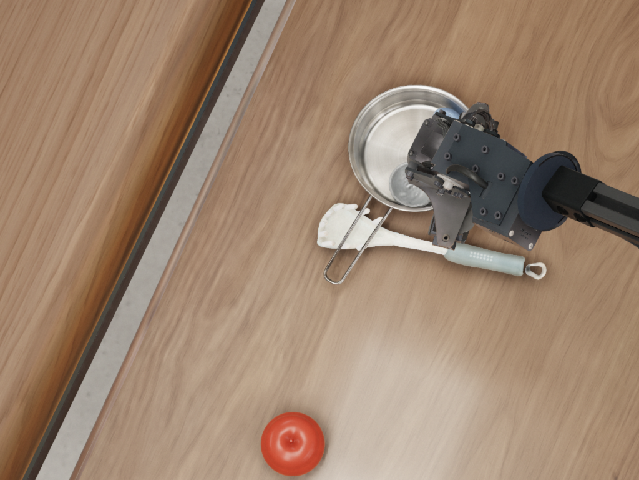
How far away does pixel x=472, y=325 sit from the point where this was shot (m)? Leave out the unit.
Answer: 1.46
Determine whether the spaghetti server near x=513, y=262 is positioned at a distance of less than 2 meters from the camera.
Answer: Yes.
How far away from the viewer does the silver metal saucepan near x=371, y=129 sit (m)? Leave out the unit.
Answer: 1.49
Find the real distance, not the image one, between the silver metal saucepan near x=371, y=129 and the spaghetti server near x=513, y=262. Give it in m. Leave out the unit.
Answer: 0.15
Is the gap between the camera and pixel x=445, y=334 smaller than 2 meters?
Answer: Yes.
